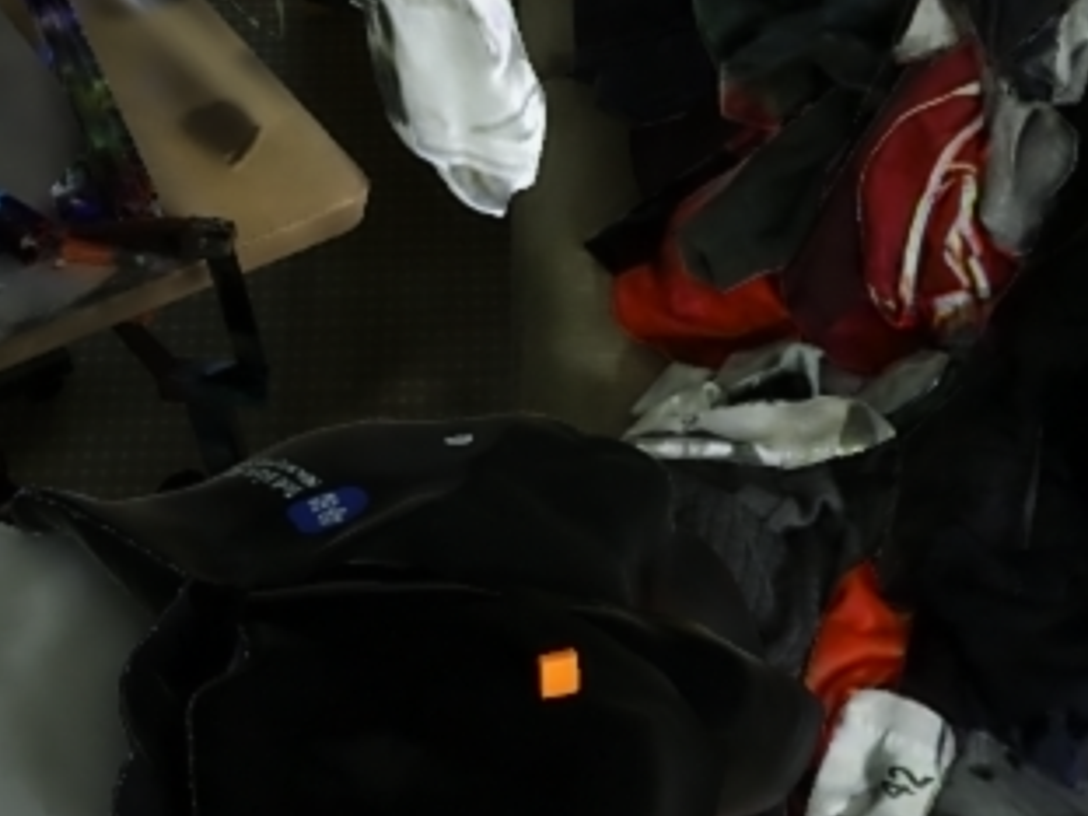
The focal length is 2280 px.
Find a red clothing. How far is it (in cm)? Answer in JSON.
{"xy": [907, 222], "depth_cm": 176.2}
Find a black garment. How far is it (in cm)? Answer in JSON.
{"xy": [386, 730], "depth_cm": 93.9}
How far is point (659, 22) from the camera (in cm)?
210.6
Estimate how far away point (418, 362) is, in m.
2.59
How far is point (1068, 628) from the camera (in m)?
1.52
